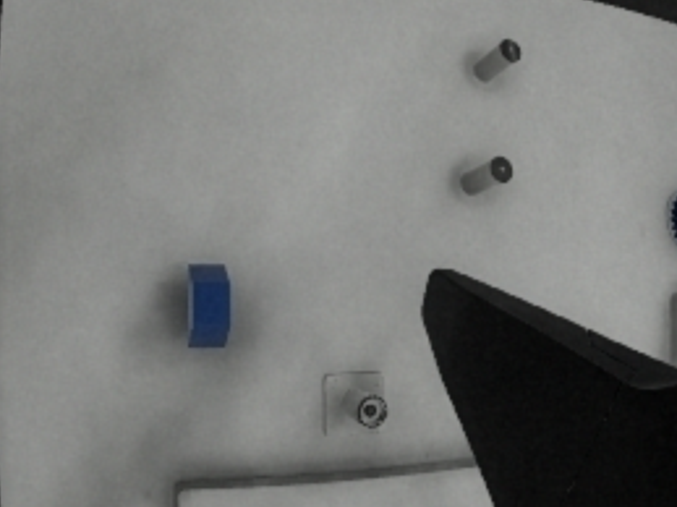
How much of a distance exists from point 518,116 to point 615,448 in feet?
0.49

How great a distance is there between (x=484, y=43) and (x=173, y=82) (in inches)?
4.16

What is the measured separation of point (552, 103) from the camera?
0.21m

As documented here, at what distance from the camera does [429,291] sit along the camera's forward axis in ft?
0.39

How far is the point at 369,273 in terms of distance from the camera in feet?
0.59

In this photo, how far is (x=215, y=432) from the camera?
161 millimetres

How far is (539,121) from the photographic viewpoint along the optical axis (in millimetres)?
203

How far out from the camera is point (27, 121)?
0.15 metres

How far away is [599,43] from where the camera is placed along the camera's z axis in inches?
8.57

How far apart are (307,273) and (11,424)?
3.66 inches

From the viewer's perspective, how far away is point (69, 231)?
156mm

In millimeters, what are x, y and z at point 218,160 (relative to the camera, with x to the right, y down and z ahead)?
(-33, -26, 170)

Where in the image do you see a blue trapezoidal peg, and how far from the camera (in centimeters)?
(202, 299), 13.8 centimeters

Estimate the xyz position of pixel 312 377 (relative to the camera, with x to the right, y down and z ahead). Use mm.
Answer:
(-7, 35, 170)
